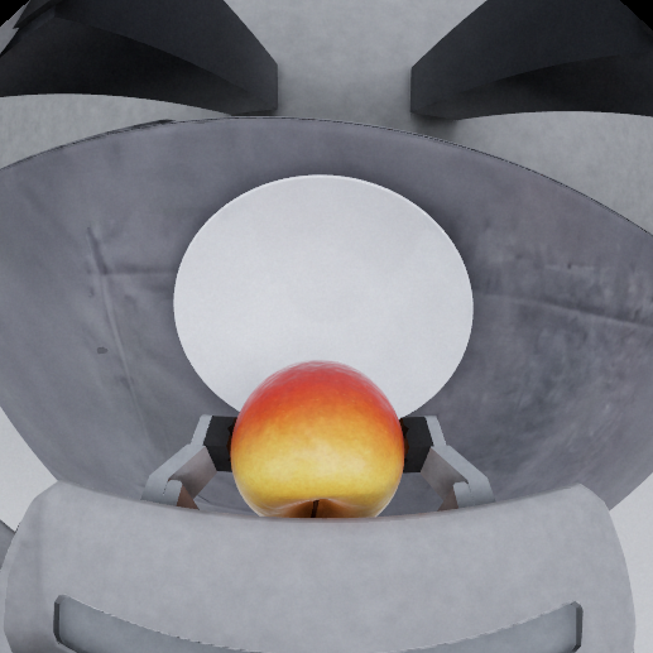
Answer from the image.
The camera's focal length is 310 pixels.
### Give the depth of the spot at (x=298, y=52) relative to the camera. [centimeters]
Around 63.0 cm

### As seen in the photo, which lies farther from the camera: the spot at (x=543, y=551) or the spot at (x=474, y=284)?
The spot at (x=474, y=284)

### Between the spot at (x=430, y=81) and the spot at (x=574, y=461), which is further from where the shot was taken?
The spot at (x=430, y=81)

### From this vantage point, how far off is the spot at (x=476, y=371) in centimeters?
Around 20.7 cm

### For the log: distance between the spot at (x=543, y=551) and the spot at (x=474, y=284) in centimeters?
Around 14.6 cm

### Is the gap between the camera and the spot at (x=404, y=269) smaller than 30 cm? Yes or no?
Yes

### What distance separates the spot at (x=574, y=461) from the spot at (x=404, y=269) in centimeters?
Around 35.4 cm

